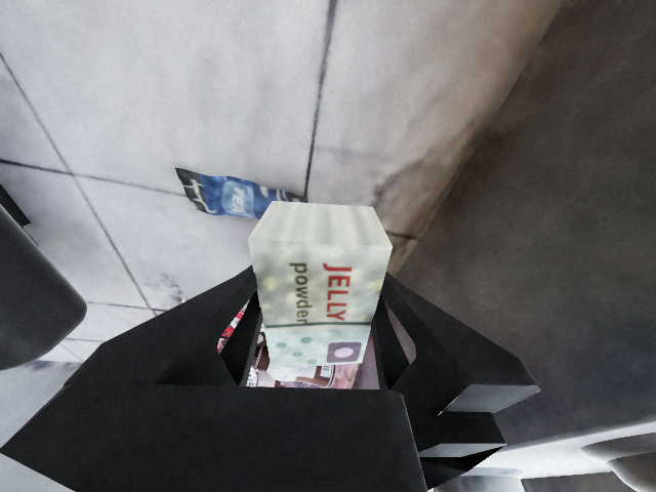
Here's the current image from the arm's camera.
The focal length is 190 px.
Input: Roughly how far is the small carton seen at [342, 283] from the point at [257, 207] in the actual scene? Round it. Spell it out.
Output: Five inches.
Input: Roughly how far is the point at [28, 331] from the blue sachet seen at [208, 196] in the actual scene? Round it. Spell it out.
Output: Seven inches.
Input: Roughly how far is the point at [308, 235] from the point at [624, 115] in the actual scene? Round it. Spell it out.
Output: Six inches.
